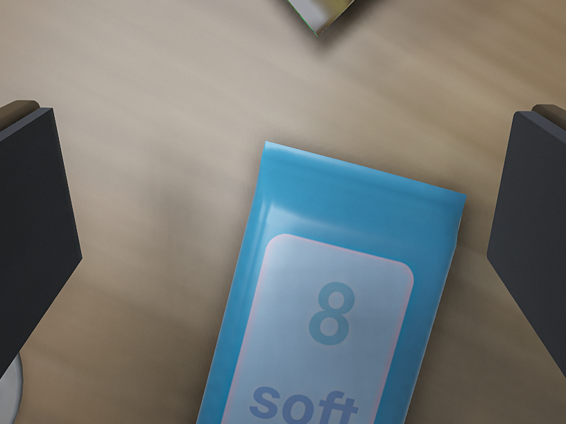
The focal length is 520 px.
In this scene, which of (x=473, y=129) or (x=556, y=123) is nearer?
(x=556, y=123)

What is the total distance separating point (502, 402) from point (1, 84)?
0.556ft

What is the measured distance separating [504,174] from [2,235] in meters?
0.078

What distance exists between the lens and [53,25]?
0.465ft

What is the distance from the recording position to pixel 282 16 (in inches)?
5.60

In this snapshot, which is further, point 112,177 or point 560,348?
point 112,177

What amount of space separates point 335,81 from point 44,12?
0.261ft

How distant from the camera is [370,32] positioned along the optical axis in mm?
143

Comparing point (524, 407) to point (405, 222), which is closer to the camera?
point (405, 222)

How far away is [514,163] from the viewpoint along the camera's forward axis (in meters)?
0.085

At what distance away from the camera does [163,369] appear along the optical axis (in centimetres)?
15.3

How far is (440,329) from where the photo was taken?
0.153 m

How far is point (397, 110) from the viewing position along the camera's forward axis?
14.6cm

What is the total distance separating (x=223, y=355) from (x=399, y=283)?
0.048m

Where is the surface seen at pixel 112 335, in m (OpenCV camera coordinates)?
(-0.049, 0.035, 0.152)

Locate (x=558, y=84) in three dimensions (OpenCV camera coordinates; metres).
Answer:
(0.078, -0.036, 0.146)

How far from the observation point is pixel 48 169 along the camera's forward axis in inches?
3.29
